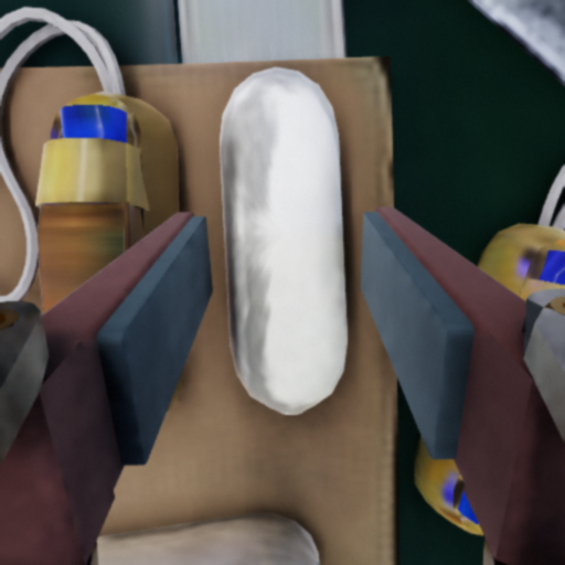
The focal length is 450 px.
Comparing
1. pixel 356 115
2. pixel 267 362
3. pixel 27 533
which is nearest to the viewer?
pixel 27 533

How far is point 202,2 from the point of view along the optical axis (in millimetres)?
141

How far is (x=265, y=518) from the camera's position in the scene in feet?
0.458

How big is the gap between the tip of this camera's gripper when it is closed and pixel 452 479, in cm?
8.0

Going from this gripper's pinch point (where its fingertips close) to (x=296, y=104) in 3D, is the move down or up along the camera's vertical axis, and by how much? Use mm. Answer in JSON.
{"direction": "up", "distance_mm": 34}

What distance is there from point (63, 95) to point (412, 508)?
0.175 meters

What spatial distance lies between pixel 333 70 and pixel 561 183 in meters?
0.077

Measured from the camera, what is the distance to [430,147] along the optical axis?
148 mm

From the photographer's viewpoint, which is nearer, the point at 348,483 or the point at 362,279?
the point at 362,279

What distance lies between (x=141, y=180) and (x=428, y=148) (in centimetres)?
9.2

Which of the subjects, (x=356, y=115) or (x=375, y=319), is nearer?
(x=375, y=319)

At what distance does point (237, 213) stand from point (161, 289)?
0.136ft

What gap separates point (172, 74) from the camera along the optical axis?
0.455ft

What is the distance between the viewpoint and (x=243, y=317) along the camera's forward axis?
106mm

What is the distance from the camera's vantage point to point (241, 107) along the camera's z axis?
0.353ft

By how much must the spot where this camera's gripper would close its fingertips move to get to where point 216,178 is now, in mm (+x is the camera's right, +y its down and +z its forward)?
(-21, -25, 30)

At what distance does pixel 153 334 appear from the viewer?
0.063 m

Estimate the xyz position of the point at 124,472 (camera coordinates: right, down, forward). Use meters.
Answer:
(-0.050, 0.060, 0.143)

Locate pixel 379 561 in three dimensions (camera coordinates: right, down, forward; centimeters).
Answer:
(3.1, 8.8, 14.3)

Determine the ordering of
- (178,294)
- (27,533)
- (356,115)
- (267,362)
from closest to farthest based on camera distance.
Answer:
(27,533)
(178,294)
(267,362)
(356,115)

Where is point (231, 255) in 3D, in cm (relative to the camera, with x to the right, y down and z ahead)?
(-1.2, -0.6, 10.8)

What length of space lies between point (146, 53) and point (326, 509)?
0.154 meters

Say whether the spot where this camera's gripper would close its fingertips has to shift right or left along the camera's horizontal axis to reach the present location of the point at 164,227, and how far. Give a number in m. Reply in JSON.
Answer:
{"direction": "left", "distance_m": 0.025}

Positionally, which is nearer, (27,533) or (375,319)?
(27,533)

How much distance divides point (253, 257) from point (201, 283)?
13mm

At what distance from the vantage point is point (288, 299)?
10.2 cm

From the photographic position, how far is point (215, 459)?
143mm
